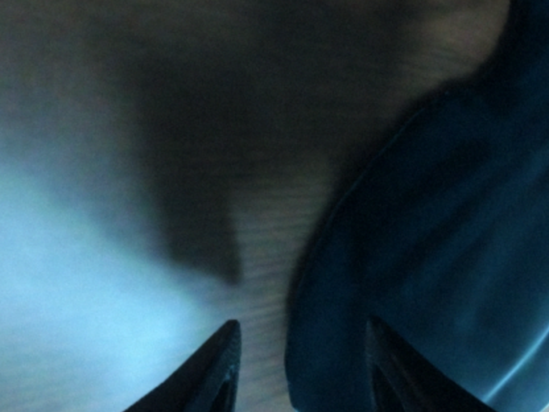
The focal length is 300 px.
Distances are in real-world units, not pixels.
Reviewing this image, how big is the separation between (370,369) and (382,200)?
0.055 meters

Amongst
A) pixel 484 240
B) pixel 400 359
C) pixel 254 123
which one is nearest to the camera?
pixel 400 359

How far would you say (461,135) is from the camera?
0.338 feet

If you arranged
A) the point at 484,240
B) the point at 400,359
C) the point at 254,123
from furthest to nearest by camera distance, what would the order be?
1. the point at 484,240
2. the point at 254,123
3. the point at 400,359

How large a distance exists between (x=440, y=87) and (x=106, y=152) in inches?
4.62

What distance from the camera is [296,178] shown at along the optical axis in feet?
0.346

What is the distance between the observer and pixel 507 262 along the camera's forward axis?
131 millimetres

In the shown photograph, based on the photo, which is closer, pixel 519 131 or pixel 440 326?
pixel 519 131

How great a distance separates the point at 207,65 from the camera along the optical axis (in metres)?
0.086

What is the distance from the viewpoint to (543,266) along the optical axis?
0.450 feet

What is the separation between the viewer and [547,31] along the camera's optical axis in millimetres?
95

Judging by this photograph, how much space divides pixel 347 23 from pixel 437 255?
90 millimetres

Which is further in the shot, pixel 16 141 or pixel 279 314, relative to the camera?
pixel 279 314

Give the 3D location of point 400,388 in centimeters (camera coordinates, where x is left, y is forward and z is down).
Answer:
(-2.8, 6.2, 4.0)

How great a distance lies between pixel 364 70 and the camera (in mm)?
99

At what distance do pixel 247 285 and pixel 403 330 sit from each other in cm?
7.0

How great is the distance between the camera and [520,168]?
0.114 metres

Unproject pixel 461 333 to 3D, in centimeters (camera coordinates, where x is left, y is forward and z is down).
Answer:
(-9.4, 13.6, 6.4)

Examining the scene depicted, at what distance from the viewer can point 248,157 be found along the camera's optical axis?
0.098 m

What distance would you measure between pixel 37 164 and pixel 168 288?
1.96 inches

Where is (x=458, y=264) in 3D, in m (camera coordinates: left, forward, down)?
(-0.080, 0.117, 0.025)

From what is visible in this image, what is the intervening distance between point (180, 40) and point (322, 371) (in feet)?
0.418

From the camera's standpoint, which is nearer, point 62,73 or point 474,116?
point 62,73
